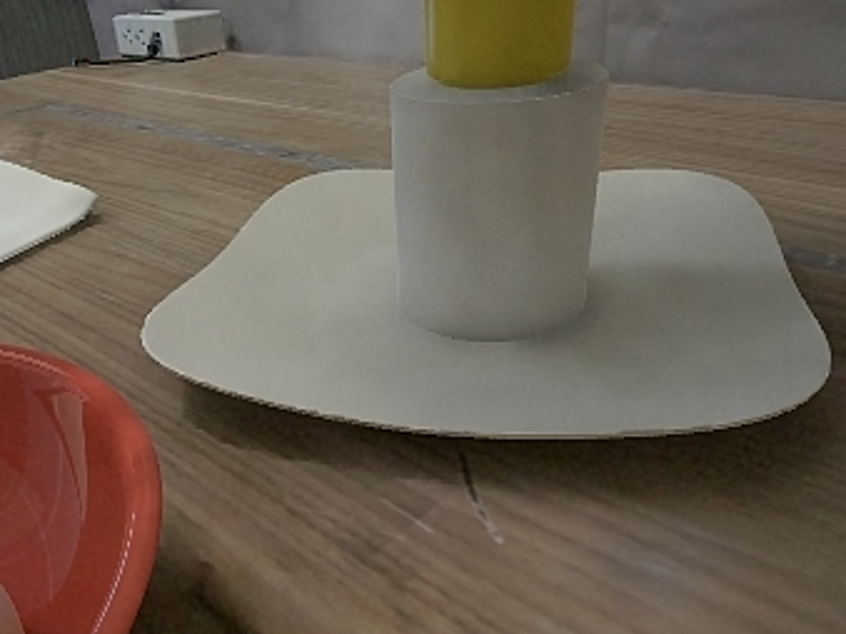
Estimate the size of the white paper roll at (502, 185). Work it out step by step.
Physical size ≈ 8.2 cm
Opposite edges: (499, 90), (508, 341)
Size in the image = √((508 - 499)² + (341 - 90)²) = 251 px
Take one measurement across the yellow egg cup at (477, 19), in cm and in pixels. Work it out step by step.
Physical size ≈ 4.5 cm
Opposite edges: (424, 25), (576, 10)
Size in the image = √((576 - 424)² + (25 - 10)²) = 153 px
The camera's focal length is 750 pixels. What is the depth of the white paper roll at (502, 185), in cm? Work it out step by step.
Distance = focal length × physical size / size in the image = 750 × 8.2 / 251 = 24.5 cm
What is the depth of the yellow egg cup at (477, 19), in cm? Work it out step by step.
Distance = focal length × physical size / size in the image = 750 × 4.5 / 153 = 22.1 cm
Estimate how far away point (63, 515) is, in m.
0.173
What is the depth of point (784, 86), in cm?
51.4
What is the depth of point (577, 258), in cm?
25.5
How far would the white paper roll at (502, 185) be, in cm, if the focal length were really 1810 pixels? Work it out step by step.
Distance = focal length × physical size / size in the image = 1810 × 8.2 / 251 = 59.1 cm
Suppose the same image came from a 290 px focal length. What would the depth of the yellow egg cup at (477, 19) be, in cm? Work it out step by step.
Distance = focal length × physical size / size in the image = 290 × 4.5 / 153 = 8.5 cm
